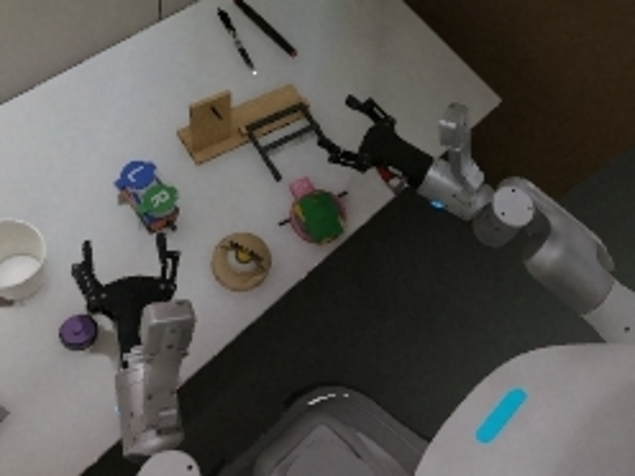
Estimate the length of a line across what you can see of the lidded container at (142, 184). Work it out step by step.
Actual span ~ 9.5 cm
Edge pixels: (125, 165), (168, 213)
Span in the image = sqrt((168 - 125)**2 + (213 - 165)**2) = 64 px
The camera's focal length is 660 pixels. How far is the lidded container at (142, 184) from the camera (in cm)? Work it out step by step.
Depth = focal length * actual span / span in the image = 660 * 9.5 / 64 = 98.0 cm
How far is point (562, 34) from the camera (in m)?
1.355
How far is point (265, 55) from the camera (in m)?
1.193
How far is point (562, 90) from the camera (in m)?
1.448
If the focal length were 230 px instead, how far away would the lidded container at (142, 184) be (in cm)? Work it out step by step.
Depth = focal length * actual span / span in the image = 230 * 9.5 / 64 = 34.1 cm
